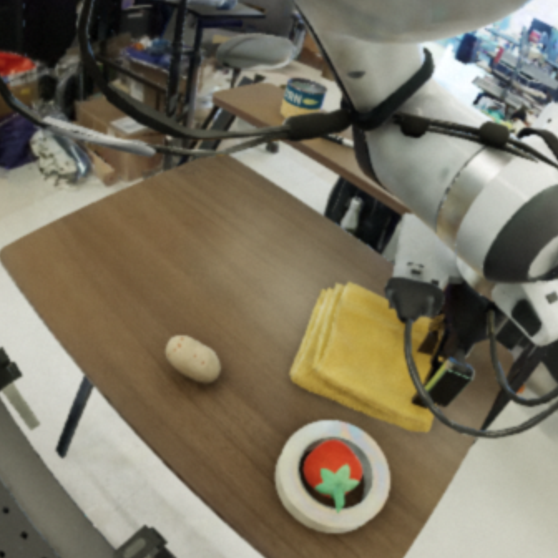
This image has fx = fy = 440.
From the image, the width of the red tomato is estimated at 51mm.
The red tomato lies at roughly 380mm from the camera.
The distance from the camera to the beige potato comes out to 442mm.
